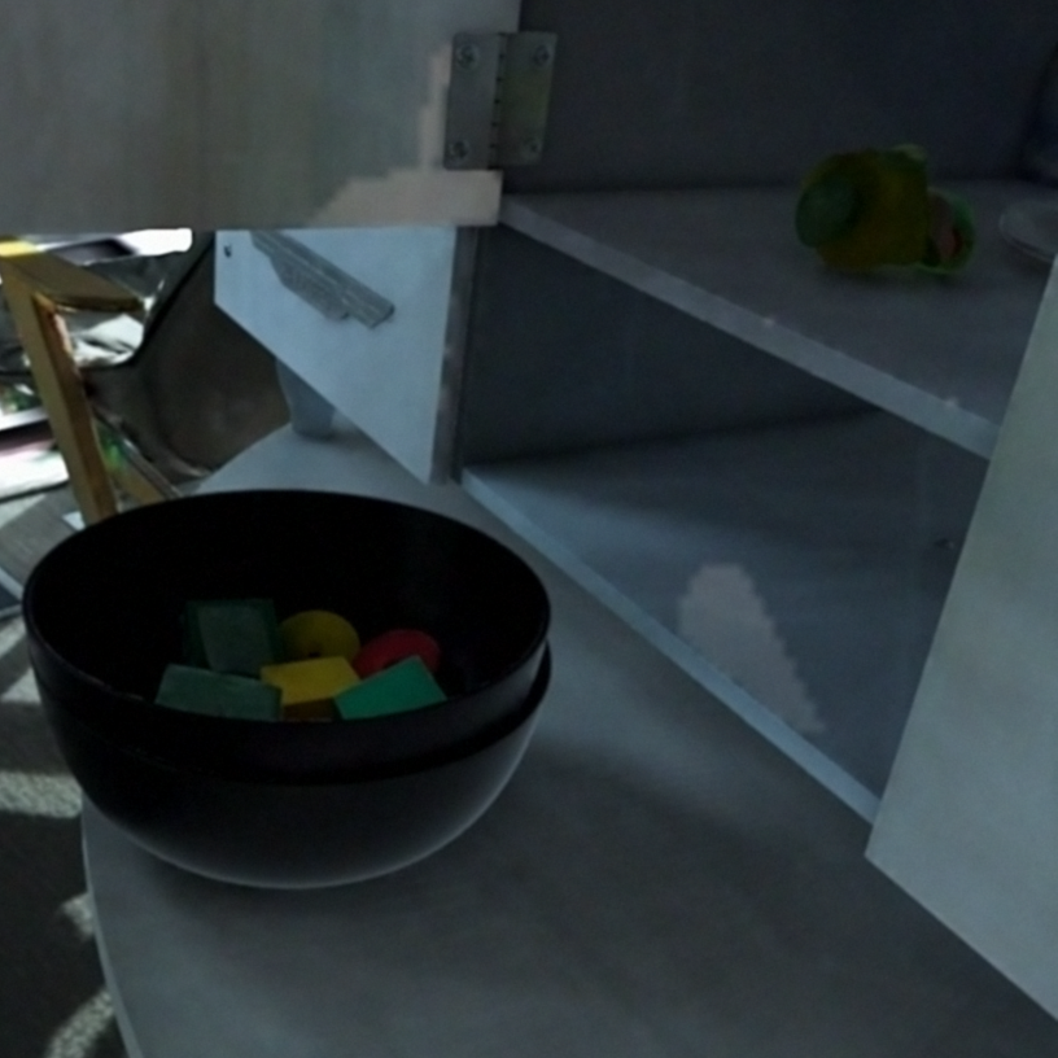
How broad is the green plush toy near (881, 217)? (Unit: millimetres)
In reality, the green plush toy near (881, 217) is 35 mm wide.
